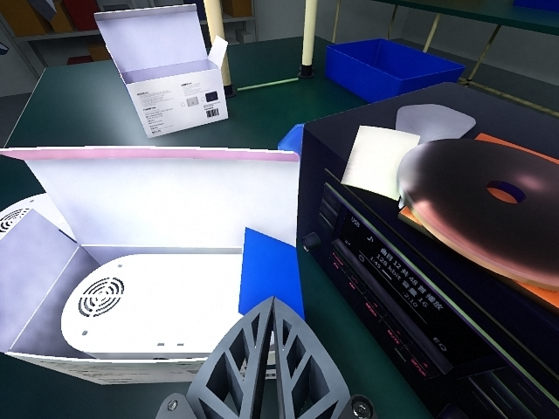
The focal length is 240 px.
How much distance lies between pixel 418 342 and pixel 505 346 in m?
0.052

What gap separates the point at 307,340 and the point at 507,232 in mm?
106

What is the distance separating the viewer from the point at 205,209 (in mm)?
166

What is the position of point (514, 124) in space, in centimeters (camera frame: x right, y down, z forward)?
(20.2, -7.3, 20.2)

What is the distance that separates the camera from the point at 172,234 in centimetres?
17.7

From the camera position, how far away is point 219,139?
47.0 cm

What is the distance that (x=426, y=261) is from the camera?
13.5cm

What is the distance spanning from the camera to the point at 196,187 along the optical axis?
15.8 centimetres

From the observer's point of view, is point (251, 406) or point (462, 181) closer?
point (251, 406)

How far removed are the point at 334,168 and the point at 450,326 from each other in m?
0.125

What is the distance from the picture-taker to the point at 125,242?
0.591 feet

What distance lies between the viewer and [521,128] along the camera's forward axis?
0.197 m

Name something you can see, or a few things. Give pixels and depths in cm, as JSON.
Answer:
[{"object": "dark round disc", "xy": [457, 190], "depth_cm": 13.0}, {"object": "open box", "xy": [171, 36], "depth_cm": 45.3}, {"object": "white paper sheet", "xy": [374, 172], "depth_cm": 15.3}]

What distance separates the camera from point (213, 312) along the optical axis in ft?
0.513

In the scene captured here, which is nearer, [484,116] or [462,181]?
[462,181]

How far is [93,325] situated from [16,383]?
14.5 cm

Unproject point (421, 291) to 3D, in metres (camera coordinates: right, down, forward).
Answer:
(0.090, 0.052, 0.149)

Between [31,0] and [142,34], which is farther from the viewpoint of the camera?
[142,34]
